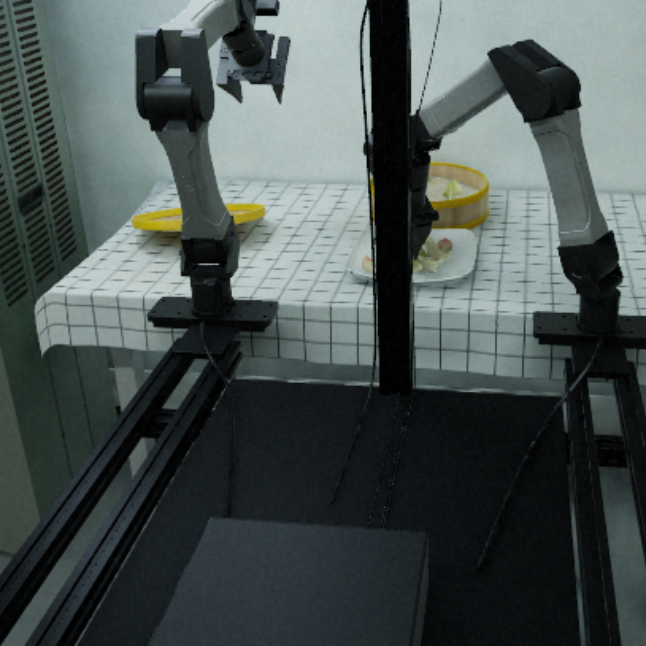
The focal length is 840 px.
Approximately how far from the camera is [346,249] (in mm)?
1641

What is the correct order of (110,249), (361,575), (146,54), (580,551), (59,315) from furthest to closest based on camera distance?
(110,249)
(59,315)
(146,54)
(580,551)
(361,575)

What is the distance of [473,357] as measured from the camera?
4.685ft

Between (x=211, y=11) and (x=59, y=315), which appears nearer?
(x=211, y=11)

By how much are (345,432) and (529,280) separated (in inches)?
20.40

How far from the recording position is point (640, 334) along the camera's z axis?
123.6 centimetres

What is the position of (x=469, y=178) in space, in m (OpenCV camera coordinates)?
(0.326, -0.323, 1.831)

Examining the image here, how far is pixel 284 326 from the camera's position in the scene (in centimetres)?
148.1

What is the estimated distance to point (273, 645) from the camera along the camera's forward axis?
2.574 feet

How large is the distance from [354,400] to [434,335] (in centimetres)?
26.2

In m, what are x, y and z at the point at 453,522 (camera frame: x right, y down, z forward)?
(0.153, 0.229, 0.993)

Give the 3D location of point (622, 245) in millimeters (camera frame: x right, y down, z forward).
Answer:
(590, -151, 1588)

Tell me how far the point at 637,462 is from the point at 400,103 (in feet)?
1.74

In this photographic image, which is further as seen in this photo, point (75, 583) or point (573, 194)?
point (573, 194)

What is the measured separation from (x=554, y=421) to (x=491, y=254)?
0.52 metres

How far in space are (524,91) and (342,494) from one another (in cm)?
60.0

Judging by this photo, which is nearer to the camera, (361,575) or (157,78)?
(361,575)

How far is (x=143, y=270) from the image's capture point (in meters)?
1.61

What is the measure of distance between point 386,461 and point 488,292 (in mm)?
465

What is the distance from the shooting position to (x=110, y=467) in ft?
3.64

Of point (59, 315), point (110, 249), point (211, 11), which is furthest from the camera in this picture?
point (110, 249)

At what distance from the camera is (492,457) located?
1.09 meters

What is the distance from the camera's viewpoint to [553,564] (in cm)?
92.4
